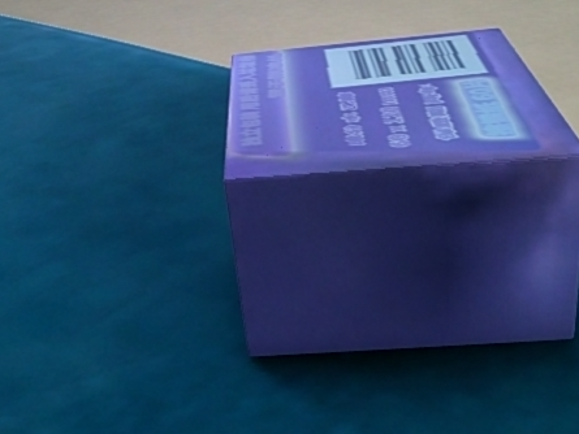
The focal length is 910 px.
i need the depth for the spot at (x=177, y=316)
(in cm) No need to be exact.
Roughly 21 cm
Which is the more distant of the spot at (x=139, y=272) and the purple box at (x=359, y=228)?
The spot at (x=139, y=272)
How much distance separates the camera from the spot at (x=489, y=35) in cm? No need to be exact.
Roughly 22 cm
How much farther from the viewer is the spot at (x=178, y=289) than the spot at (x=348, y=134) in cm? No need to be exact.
Roughly 4 cm
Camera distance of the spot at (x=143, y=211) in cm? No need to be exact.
Roughly 25 cm
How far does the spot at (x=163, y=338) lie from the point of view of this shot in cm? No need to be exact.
Roughly 20 cm
